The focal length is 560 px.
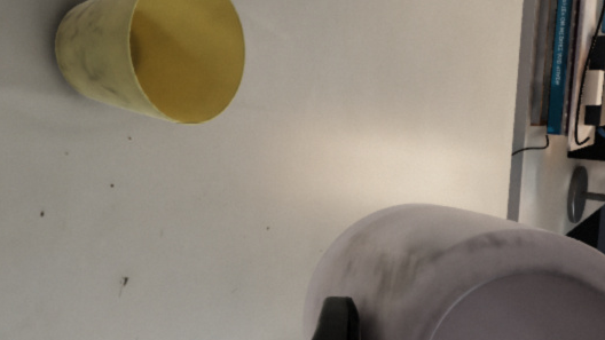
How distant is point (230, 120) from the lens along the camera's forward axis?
0.420 m

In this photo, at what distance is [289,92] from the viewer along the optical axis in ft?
1.537

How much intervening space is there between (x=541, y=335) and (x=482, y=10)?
752 millimetres

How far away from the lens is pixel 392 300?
103 millimetres

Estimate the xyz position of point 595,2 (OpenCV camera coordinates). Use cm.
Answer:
(52.8, -30.2, 99.5)

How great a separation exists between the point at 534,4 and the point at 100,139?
0.858 metres

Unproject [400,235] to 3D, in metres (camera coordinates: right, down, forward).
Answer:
(0.023, 0.015, 0.130)

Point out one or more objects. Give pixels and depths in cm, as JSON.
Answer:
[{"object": "book", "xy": [564, 42], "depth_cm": 95.3}, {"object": "yellow cup", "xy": [183, 20], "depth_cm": 32.0}]

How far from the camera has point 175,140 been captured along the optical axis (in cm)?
38.1

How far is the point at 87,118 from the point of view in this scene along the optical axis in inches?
12.97

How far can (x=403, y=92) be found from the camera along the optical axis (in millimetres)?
623

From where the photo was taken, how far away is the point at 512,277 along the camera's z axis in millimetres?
99

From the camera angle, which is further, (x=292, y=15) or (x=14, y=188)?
(x=292, y=15)

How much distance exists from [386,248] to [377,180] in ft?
1.558

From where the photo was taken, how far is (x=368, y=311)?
4.39 inches

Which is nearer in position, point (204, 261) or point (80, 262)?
point (80, 262)

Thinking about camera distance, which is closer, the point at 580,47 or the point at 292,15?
the point at 292,15

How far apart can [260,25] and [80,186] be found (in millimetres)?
187
